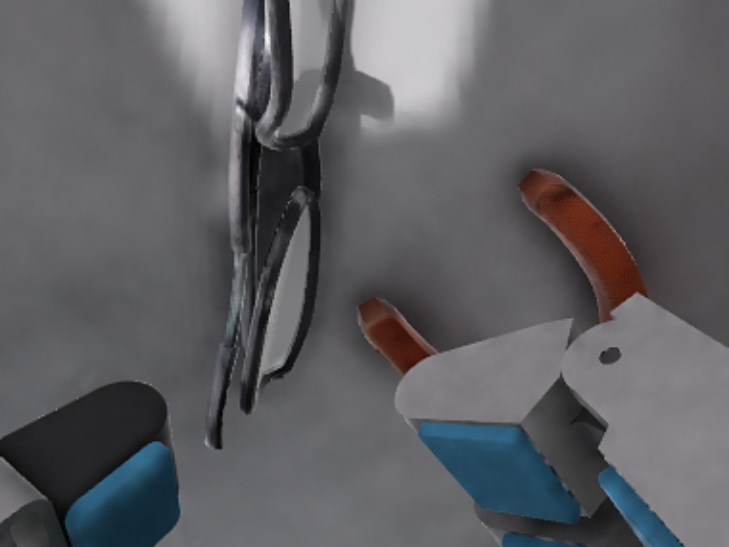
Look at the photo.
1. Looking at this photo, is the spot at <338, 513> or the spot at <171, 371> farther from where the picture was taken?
The spot at <338, 513>
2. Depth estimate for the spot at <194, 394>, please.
186 mm
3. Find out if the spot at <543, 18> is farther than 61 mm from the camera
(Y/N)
Y
